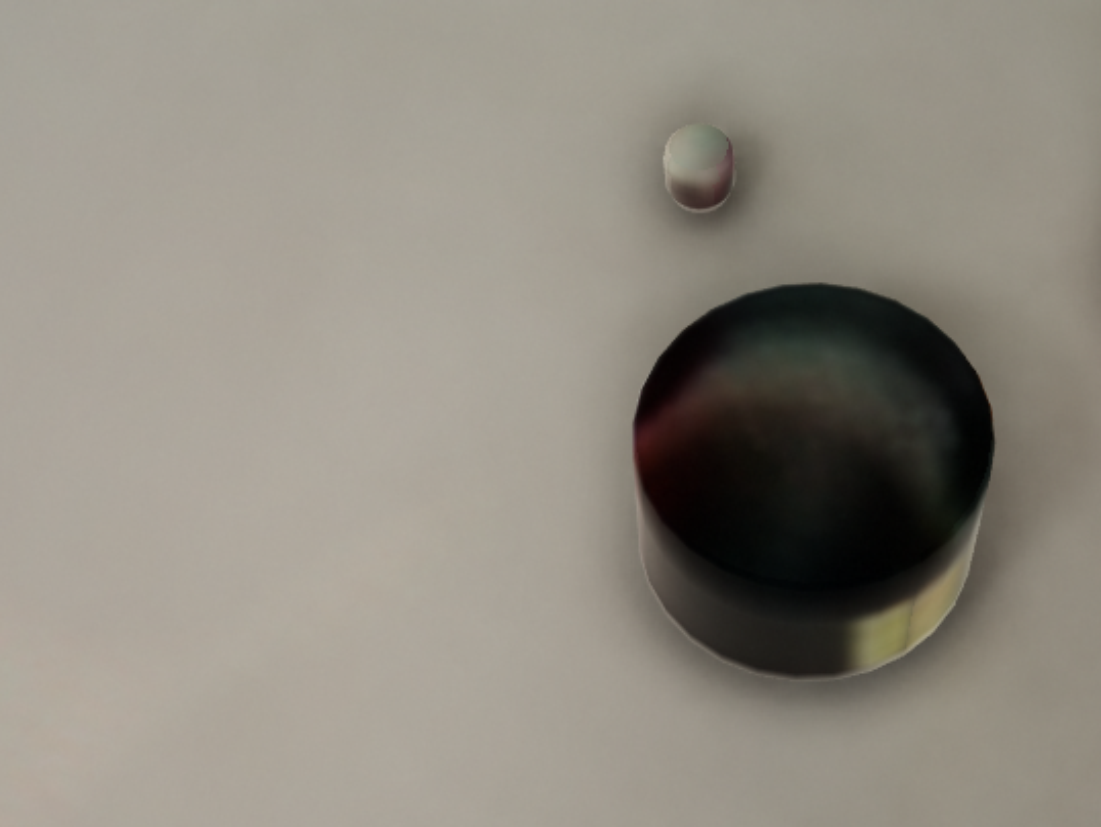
How wide does the hand have to open to take the black pot at (846, 400) (millimeters)? -> 48 millimetres
